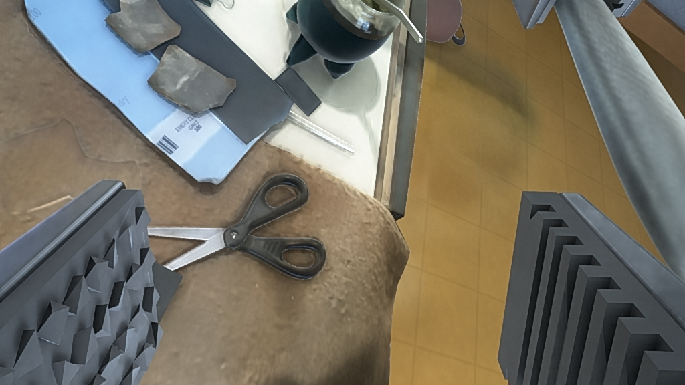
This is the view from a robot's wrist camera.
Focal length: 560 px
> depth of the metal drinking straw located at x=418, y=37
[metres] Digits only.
0.460
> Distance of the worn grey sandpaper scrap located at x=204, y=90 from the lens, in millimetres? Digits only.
500
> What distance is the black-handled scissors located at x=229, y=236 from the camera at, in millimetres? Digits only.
468
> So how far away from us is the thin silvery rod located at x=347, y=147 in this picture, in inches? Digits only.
22.6
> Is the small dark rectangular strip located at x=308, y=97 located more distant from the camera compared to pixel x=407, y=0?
no
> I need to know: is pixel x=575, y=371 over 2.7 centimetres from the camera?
yes
